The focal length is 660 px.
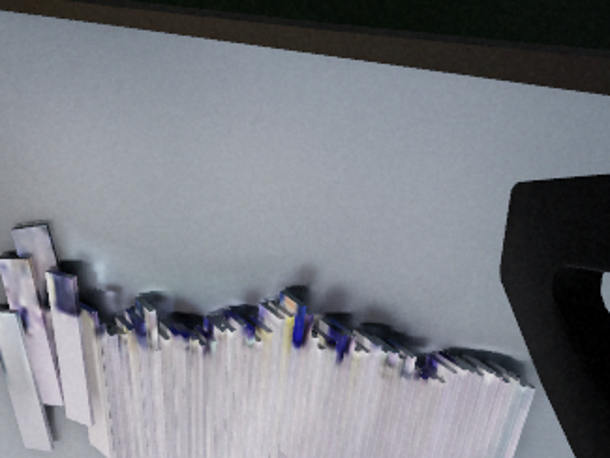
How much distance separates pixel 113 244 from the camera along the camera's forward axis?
0.305m

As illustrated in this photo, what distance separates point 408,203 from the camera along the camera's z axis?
0.307 meters

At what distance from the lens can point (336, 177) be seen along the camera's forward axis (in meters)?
0.300

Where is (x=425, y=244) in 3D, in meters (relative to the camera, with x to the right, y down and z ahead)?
(0.056, 0.007, 0.316)

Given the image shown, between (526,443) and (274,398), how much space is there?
5.43 inches

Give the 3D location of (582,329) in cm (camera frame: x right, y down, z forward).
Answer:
(3.1, 1.1, 7.8)

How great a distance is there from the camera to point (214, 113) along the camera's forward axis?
0.284 meters

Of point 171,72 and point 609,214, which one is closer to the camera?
point 609,214

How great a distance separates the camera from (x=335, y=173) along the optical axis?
0.981 feet

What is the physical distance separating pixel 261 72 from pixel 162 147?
0.056 m

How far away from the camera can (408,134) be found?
0.966ft

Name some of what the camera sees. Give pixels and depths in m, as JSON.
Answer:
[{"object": "white insert card", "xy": [21, 368], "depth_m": 0.319}, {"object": "leaflet", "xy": [124, 428], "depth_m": 0.328}]

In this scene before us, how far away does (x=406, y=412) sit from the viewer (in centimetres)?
33.3

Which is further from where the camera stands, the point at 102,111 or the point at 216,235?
the point at 216,235

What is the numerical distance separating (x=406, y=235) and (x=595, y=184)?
0.244 meters

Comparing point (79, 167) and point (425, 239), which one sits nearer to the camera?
point (79, 167)

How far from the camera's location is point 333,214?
1.007 feet

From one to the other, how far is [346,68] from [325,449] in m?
0.188
